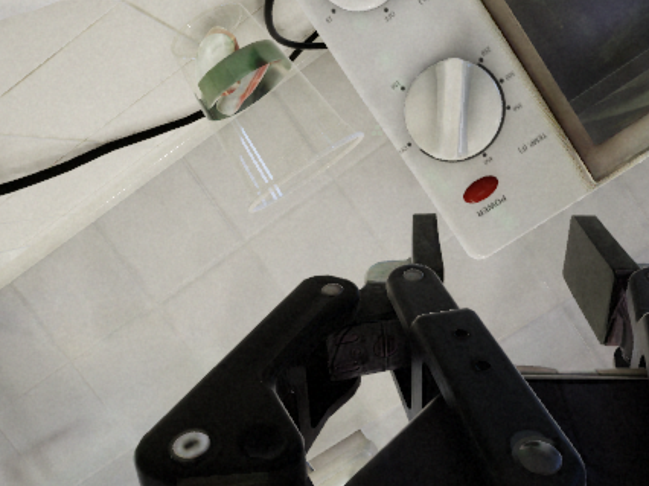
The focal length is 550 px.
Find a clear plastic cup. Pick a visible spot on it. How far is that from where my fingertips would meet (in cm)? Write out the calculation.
Where the fingertips would meet: pixel (500, 239), depth ≈ 17.1 cm
Clear plastic cup: pixel (265, 93), depth ≈ 32.7 cm
Forward = object depth - fingertip depth = 32.7 - 17.1 = 15.6 cm
Right of the fingertips ≈ -10.8 cm
Down from the fingertips ≈ -8.8 cm
Distance = √(forward² + right² + down²) = √(15.6² + (-10.8)² + (-8.8)²) = 20.9 cm
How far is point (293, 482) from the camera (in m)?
0.08
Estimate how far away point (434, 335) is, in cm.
9.5
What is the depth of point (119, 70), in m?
0.33
